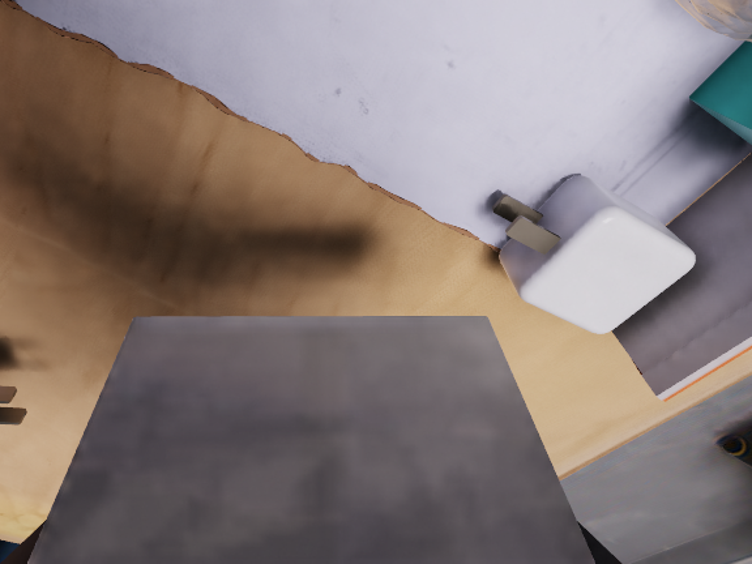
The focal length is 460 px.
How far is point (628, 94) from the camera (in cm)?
12.1
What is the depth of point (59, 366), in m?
0.190
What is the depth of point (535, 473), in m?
0.067
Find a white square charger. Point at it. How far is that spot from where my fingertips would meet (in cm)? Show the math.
Where the fingertips would meet: pixel (311, 471), depth: about 8.3 cm
White square charger: pixel (624, 257), depth: about 12.6 cm
Ahead = object depth - fingertip depth = 12.6 - 8.3 = 4.3 cm
Right of the fingertips: about 8.5 cm
Down from the fingertips: about -4.1 cm
Distance = sqrt(ahead^2 + right^2 + down^2) = sqrt(4.3^2 + 8.5^2 + (-4.1)^2) = 10.4 cm
